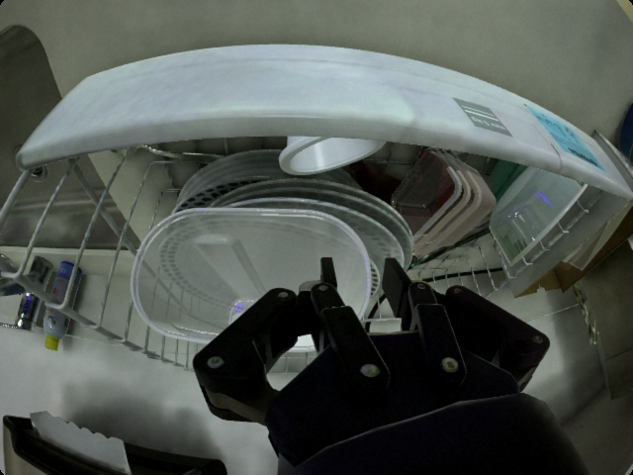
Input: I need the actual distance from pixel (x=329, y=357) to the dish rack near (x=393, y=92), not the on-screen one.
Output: 12.5 cm
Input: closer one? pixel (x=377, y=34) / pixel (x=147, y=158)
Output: Pixel (x=377, y=34)
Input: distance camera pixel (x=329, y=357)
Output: 8.3 cm
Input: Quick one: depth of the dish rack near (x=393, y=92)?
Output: 12.1 cm
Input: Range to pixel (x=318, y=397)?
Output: 6.7 cm
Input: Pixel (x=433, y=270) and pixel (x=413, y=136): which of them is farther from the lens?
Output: Pixel (x=433, y=270)
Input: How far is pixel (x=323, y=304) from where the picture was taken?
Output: 10.9 cm
